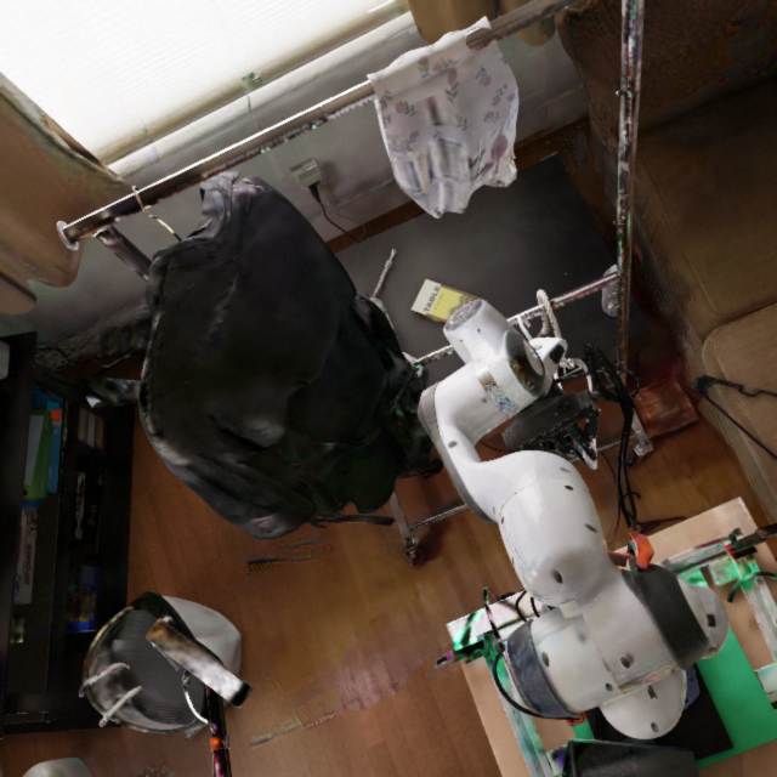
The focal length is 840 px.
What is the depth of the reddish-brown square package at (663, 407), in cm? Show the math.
Real span ≈ 13.4 cm
Edges: (641, 416), (687, 398)
Span in pixels = √((687 - 641)² + (416 - 398)²) = 49 px
Distance from the camera = focal length × real span / span in pixels = 840 × 13.4 / 49 = 229.7 cm
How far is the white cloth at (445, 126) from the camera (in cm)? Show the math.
Real span ≈ 18.2 cm
Edges: (387, 154), (518, 93)
Span in pixels = √((518 - 387)² + (154 - 93)²) = 145 px
Distance from the camera = focal length × real span / span in pixels = 840 × 18.2 / 145 = 105.4 cm
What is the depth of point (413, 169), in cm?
106.7
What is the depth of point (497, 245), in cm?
217.5
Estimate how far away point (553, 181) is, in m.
2.194
